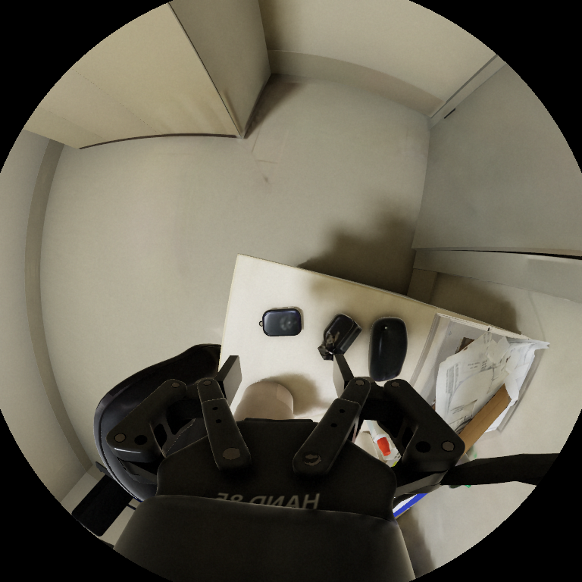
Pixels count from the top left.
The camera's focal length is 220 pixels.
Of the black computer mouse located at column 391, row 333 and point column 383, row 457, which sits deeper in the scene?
Point column 383, row 457

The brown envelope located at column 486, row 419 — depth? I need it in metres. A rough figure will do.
0.27 m

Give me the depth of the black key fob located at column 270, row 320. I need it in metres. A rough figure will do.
0.30 m

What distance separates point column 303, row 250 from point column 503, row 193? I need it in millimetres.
881 mm

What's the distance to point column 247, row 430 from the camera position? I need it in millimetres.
73 mm

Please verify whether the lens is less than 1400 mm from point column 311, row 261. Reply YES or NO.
YES

